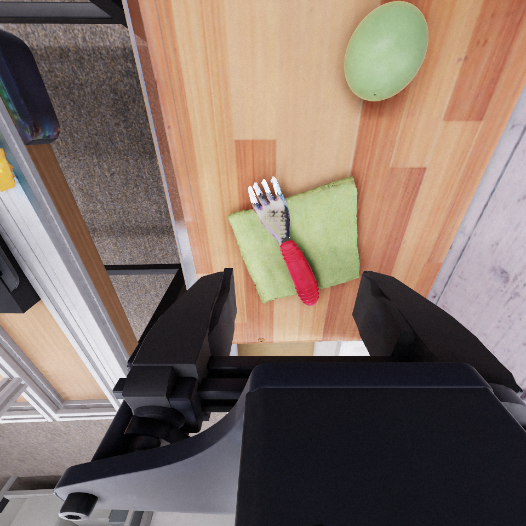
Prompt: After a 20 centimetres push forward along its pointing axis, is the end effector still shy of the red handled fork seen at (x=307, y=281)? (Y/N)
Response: N

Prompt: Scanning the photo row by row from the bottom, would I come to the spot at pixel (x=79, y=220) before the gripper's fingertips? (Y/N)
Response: N

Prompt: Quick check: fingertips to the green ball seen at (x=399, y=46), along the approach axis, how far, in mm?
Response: 69 millimetres

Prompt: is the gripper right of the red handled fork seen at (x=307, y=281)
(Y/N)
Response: N

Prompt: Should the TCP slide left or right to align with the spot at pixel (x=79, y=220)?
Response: left

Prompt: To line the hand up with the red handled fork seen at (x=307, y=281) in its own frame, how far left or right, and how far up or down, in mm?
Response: right: 24 millimetres; down: 60 millimetres

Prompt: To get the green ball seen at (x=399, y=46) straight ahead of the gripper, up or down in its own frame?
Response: up

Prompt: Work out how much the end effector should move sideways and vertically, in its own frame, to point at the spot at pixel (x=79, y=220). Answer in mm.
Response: left: 195 millimetres; down: 16 millimetres

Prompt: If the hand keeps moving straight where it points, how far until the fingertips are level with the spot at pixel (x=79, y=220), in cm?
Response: 13.3 centimetres

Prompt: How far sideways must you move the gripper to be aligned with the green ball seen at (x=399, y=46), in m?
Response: right: 0.052 metres

